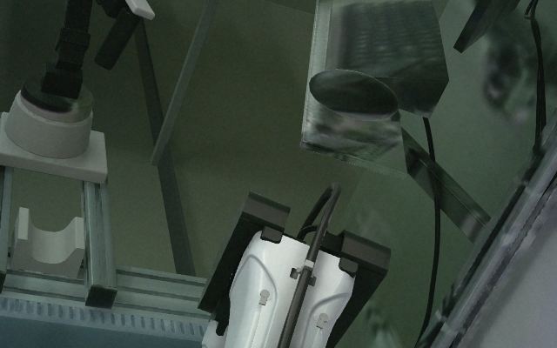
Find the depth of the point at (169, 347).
95.8 centimetres.
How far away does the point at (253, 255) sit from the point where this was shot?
47.6 centimetres.
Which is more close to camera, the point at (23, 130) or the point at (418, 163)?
The point at (418, 163).
